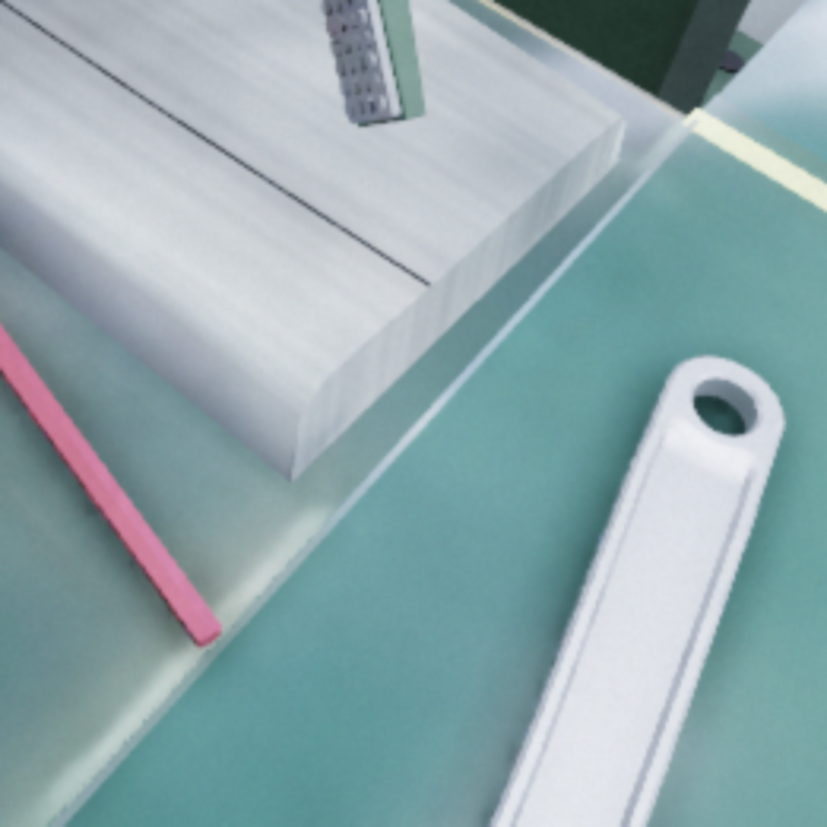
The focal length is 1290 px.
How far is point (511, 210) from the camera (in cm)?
31.0
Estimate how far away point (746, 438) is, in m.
0.30
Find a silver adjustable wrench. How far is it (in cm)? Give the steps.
Location: (594, 758)
Opposite edges: (583, 583), (712, 634)
Size in pixels = √((712 − 583)² + (634 − 583)²) = 139 px
Physical size ≈ 2.8 cm
Depth = focal length × physical size ÷ size in pixels = 1290 × 2.8 ÷ 139 = 26.0 cm
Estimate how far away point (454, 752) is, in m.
0.25
